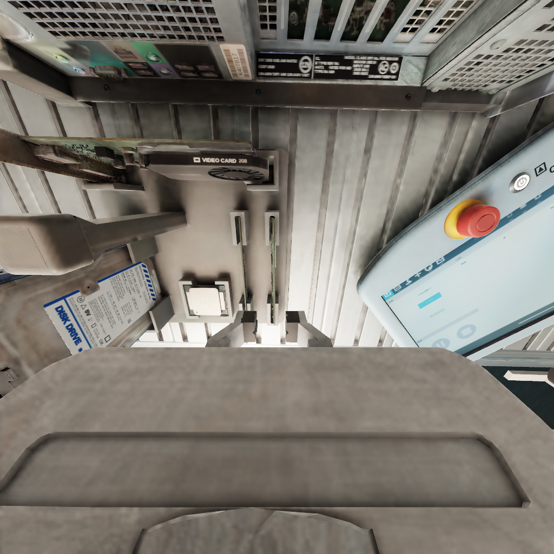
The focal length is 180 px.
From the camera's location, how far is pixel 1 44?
0.393ft

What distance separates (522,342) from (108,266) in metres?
0.58

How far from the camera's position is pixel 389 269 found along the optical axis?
0.20 meters

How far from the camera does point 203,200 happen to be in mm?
206

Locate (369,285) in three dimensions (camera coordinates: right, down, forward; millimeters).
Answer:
(107, 10, 209)

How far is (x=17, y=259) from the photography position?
87 millimetres

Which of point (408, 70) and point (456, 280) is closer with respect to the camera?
point (408, 70)

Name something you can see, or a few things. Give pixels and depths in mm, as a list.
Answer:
- green ram (274, 249): 196 mm
- silver cpu (203, 306): 244 mm

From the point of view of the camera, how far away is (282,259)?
23.3 cm

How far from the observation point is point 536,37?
4.23 inches

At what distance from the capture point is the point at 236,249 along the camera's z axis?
0.23 meters

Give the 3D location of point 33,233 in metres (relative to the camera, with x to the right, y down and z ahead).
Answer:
(-0.111, -0.020, 0.083)

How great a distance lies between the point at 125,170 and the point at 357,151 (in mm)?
249

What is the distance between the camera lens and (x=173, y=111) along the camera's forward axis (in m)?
0.19

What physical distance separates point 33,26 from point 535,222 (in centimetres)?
43.1

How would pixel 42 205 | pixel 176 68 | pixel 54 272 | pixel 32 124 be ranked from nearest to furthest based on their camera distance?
pixel 54 272, pixel 176 68, pixel 32 124, pixel 42 205

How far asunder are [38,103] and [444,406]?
1.265 feet

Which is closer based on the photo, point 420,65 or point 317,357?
point 317,357
